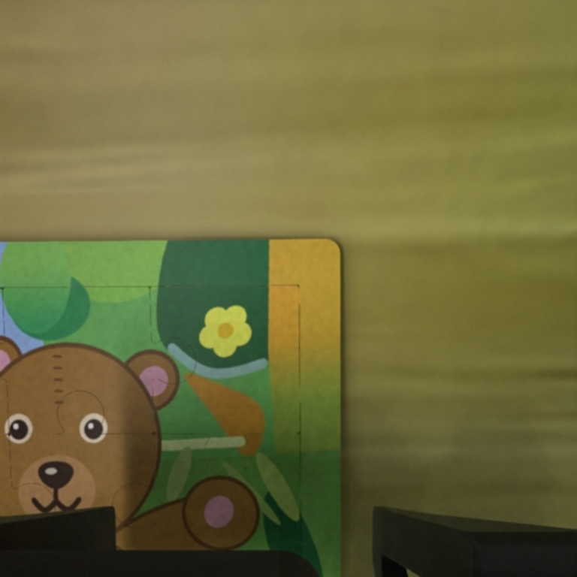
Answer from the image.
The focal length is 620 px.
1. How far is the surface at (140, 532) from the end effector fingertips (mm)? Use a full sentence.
The gap from the gripper tips to the surface at (140, 532) is around 37 mm.
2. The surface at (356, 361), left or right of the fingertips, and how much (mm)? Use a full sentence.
The lateral offset of the surface at (356, 361) from the gripper fingertips is 31 mm right.
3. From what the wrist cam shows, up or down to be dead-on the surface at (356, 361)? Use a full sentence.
Per the wrist feed, pointing the jaws at the surface at (356, 361) needs a move up.
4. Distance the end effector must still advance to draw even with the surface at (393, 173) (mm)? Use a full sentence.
Ignoring sideways offset, the surface at (393, 173) is ahead of the fingertips along the tool axis by 23 mm.
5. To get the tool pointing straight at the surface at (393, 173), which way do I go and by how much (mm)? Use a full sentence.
Aiming the tool tip at the surface at (393, 173) without moving forward requires 40 mm right and 93 mm up.
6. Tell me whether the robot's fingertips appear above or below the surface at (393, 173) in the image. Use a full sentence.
The robot's fingertips appear below the surface at (393, 173) in the image.
